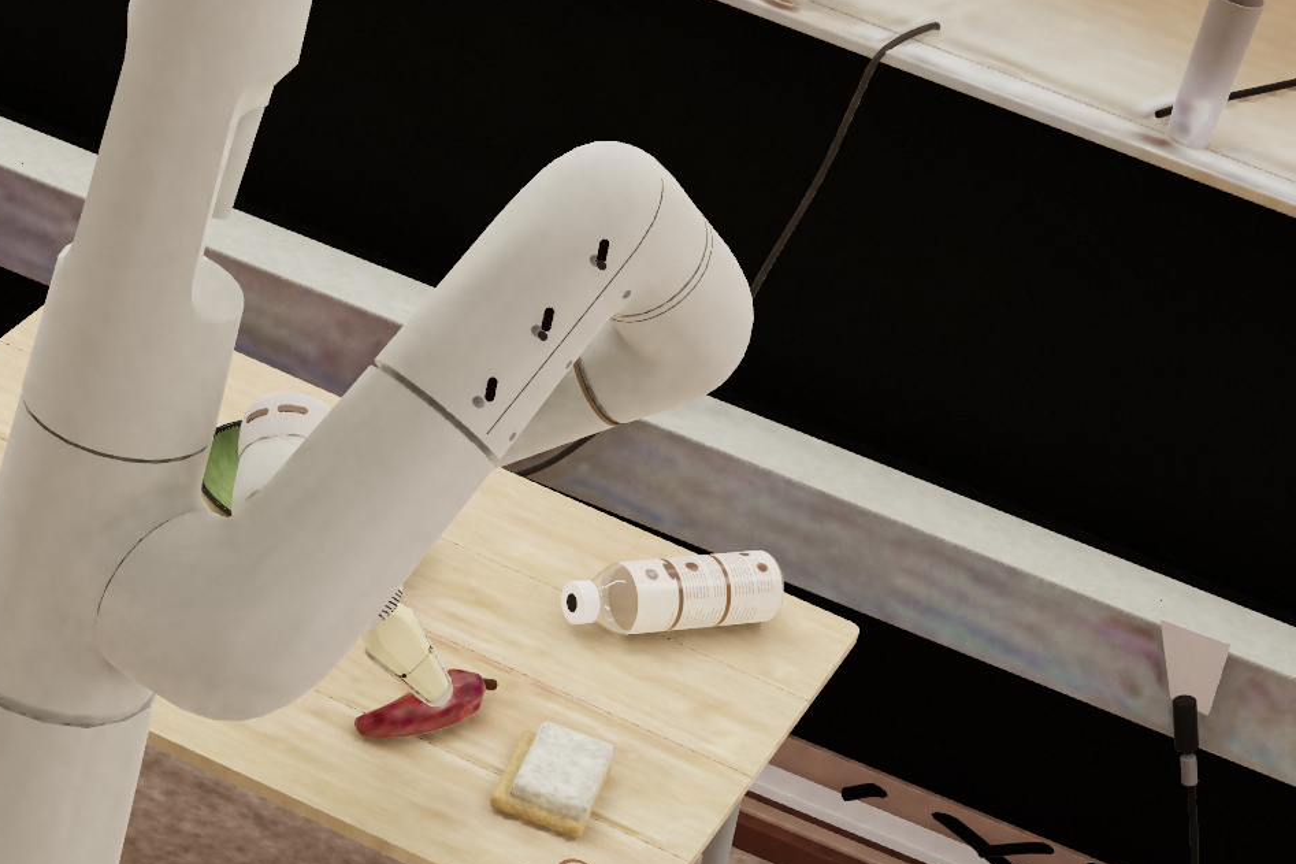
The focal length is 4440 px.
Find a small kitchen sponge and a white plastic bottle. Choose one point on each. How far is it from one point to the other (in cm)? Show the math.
Small kitchen sponge: at (579, 766), depth ≈ 361.5 cm
White plastic bottle: at (637, 585), depth ≈ 382.9 cm
Gap in the image plane ≈ 14.8 cm
Depth gap = 382.9 − 361.5 = 21.4 cm
Total distance = √(gap in the image plane² + depth gap²) = √(14.8² + 21.4²) = 26.0 cm
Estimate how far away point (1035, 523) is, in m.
4.30
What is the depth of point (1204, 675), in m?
4.17
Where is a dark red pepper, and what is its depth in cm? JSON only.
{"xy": [419, 720], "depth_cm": 363.3}
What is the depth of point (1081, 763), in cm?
441.5
